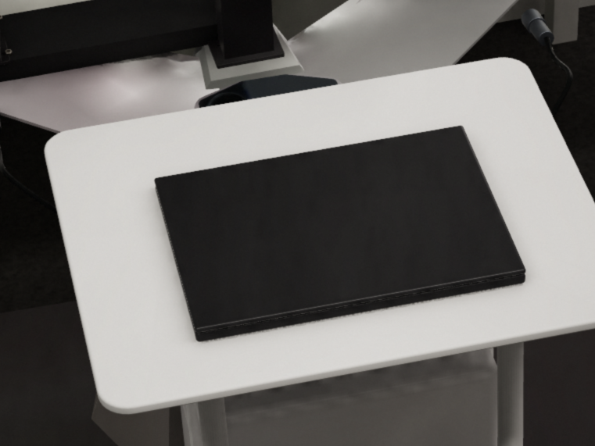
What's the depth to the laptop computer at (342,244)? Answer in a sentence.
Answer: The camera sees the laptop computer at (342,244) at a depth of 7.7 feet.
For this image, determine the depth of point (346,205). Answer in a sentence.
Answer: Looking through the camera, point (346,205) is about 7.8 feet away.
Which of point (206,299) or point (411,31) is the shorter distance from the camera? Answer in a sentence.
Answer: Of point (206,299) and point (411,31), the camera is closer to point (206,299).
What's the depth of point (575,133) in this frame? Answer in a sentence.
Answer: Judging by eye, point (575,133) is 12.4 feet from the camera.
Guess how far point (193,372) is from the lens. Answer in a sentence.
Answer: Measured from the camera, point (193,372) is 7.4 feet away.
